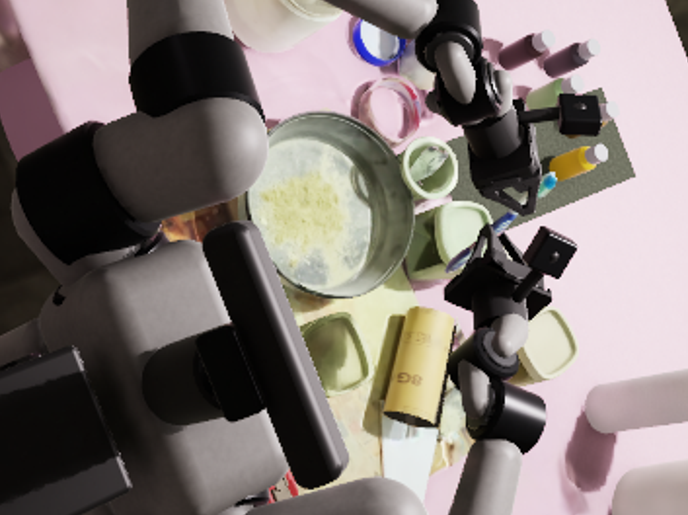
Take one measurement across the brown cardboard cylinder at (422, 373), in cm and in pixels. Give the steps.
True size ~ 14.8 cm
Opposite edges: (409, 425), (438, 310)
Apparent size = sqrt((438 - 409)**2 + (425 - 310)**2) = 119 px
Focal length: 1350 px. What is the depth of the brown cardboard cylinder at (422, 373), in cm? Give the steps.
Depth = focal length * true size / apparent size = 1350 * 14.8 / 119 = 167.9 cm
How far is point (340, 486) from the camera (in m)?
1.012
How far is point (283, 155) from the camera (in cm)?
164.9
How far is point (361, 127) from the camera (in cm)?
166.0
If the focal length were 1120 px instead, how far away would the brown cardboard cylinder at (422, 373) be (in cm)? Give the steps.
Depth = focal length * true size / apparent size = 1120 * 14.8 / 119 = 139.3 cm
